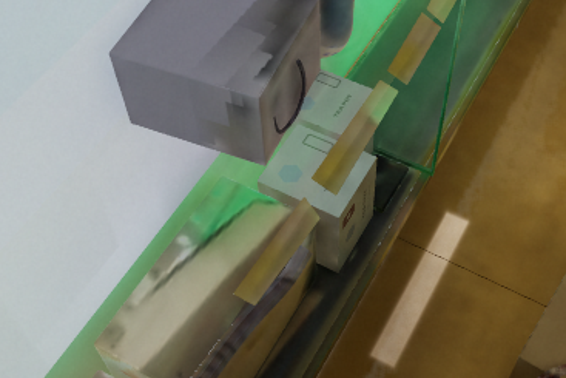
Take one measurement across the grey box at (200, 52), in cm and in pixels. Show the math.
Physical size ≈ 16.2 cm
Edges: (126, 29), (309, 88)
Size in pixels = √((309 − 126)² + (88 − 29)²) = 192 px
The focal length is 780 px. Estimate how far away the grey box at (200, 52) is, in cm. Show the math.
Distance = focal length × physical size / size in pixels = 780 × 16.2 / 192 = 65.8 cm
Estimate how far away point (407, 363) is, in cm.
115.0
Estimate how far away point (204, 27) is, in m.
0.65
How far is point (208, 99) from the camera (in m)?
0.63
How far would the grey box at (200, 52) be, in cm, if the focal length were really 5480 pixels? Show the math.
Distance = focal length × physical size / size in pixels = 5480 × 16.2 / 192 = 462.4 cm
